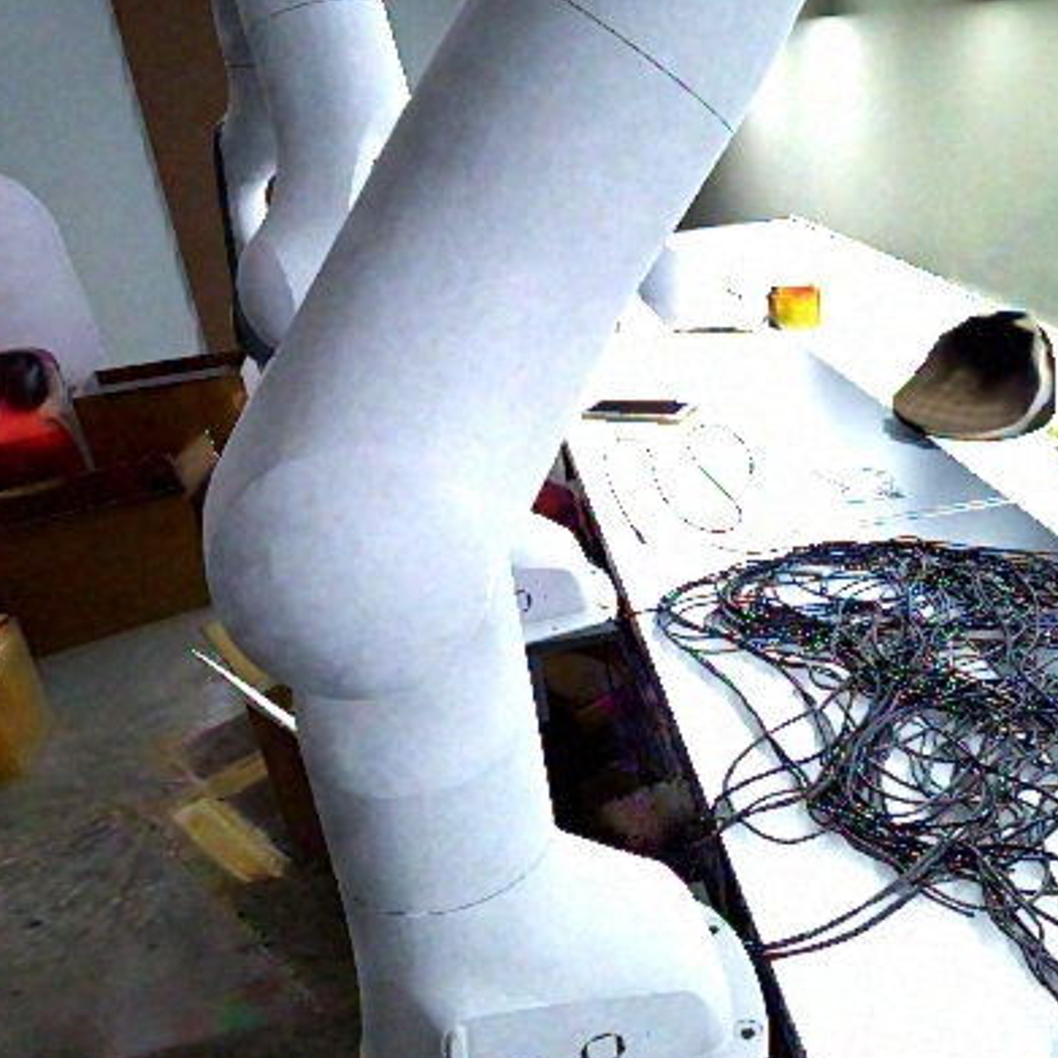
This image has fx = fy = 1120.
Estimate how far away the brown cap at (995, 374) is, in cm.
143.5
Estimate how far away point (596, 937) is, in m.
0.552
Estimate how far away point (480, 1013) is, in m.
0.527
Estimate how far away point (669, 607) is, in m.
1.049
